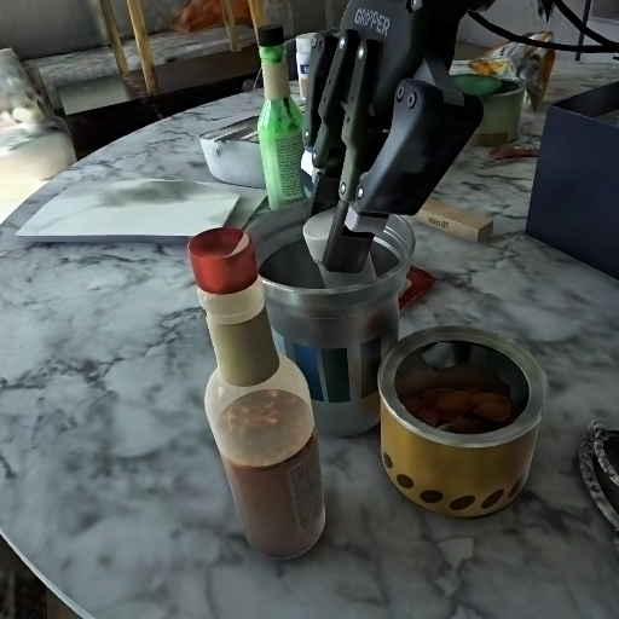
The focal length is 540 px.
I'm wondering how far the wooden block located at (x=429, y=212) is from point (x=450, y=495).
316 millimetres

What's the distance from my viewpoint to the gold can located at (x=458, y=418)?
Maybe 315 millimetres.

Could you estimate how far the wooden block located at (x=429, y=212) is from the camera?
It's about 524 millimetres away.

